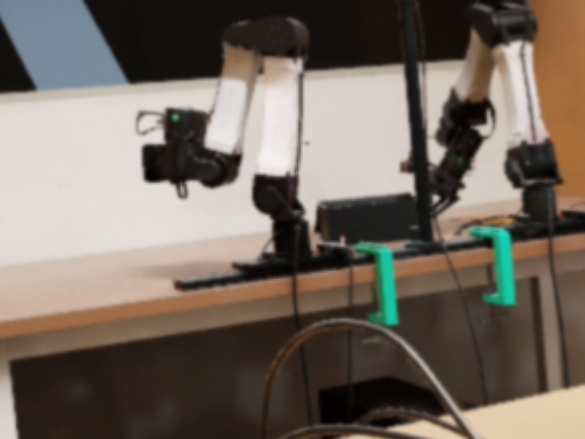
pixel 105,311 further than 1 m from cam
Reply YES or NO.
=> YES
Ranking pixel 449,295 and pixel 49,93 by distance from the camera, which comes out farther?
=> pixel 449,295
Pixel 151,387: more than 1 m from the lens or not? Reply YES or NO.
=> YES
depth of pixel 567,177
=> 2.85 m
If you measured straight from pixel 91,431 to pixel 105,311 with a ruler, what would you get?
=> 0.96 m
